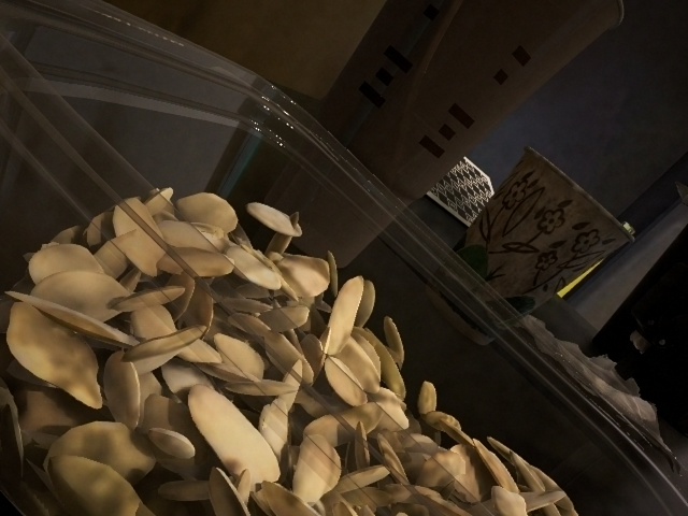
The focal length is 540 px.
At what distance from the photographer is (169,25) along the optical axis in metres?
0.416

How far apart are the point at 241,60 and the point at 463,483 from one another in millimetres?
481

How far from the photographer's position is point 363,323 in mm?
174

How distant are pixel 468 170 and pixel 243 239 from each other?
76.7 cm

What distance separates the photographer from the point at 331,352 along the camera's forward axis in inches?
5.71

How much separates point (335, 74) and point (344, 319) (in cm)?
63.8

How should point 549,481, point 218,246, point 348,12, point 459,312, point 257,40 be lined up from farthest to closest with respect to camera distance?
1. point 348,12
2. point 257,40
3. point 459,312
4. point 549,481
5. point 218,246

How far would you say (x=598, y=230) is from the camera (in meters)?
0.311

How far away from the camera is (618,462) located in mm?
372

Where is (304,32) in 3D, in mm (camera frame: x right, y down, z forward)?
(-42, -244, 583)

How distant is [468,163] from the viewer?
0.896 meters

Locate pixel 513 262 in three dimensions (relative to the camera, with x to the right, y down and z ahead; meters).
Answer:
(0.103, 0.003, 0.328)

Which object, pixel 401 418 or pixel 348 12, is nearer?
pixel 401 418

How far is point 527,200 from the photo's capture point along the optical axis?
1.058ft

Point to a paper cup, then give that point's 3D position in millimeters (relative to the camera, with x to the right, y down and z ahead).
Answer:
(538,226), at (115, -19, 318)

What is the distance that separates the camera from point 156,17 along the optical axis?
40.0 cm

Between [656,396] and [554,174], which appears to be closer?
[554,174]

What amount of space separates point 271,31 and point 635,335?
43.9 centimetres
